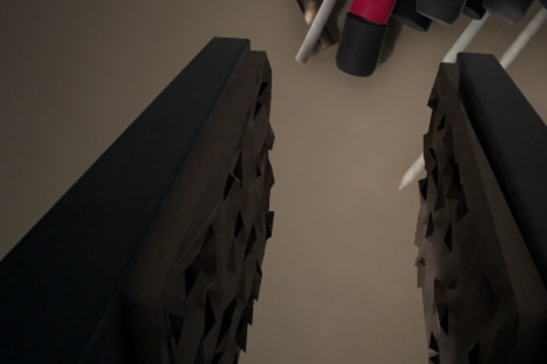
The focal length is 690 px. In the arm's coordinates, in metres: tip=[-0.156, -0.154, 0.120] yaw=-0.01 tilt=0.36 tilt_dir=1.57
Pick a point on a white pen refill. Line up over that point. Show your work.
White pen refill: at (545, 15)
Where the gripper would land: (350, 124)
Error right in the picture ≈ 0.047 m
Error up in the picture ≈ 0.030 m
Picture right, in the arm's axes = (cos(yaw), sin(yaw)) = (cos(-0.01), sin(-0.01)) = (1.000, -0.010)
Picture up, in the arm's axes = (-sin(yaw), cos(yaw)) = (0.010, 1.000)
Move = error right × picture right + error up × picture up = 0.047 × (1.000, -0.010) + 0.030 × (0.010, 1.000) = (0.047, 0.030) m
New position = tip + move = (-0.156, -0.154) + (0.047, 0.030) = (-0.109, -0.124) m
Distance to move = √(0.047² + 0.030²) = 0.056 m
Lined up before moving (within 0.02 m)? 0.056 ≥ 0.02, so no
